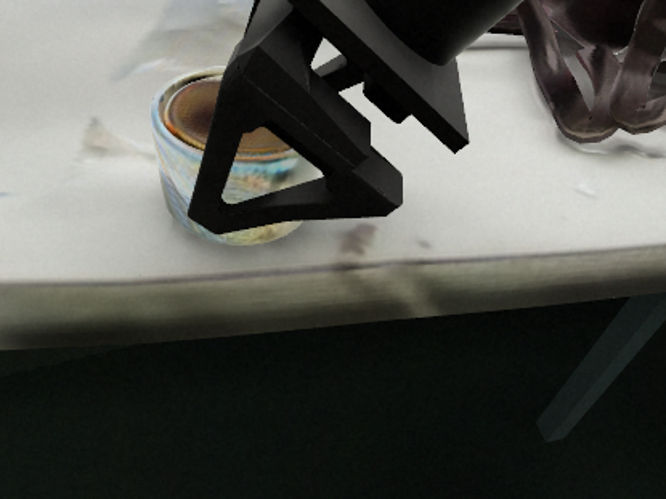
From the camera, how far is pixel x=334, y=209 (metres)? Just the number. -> 0.190
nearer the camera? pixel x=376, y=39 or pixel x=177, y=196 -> pixel x=376, y=39
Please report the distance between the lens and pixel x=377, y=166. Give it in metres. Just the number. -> 0.184
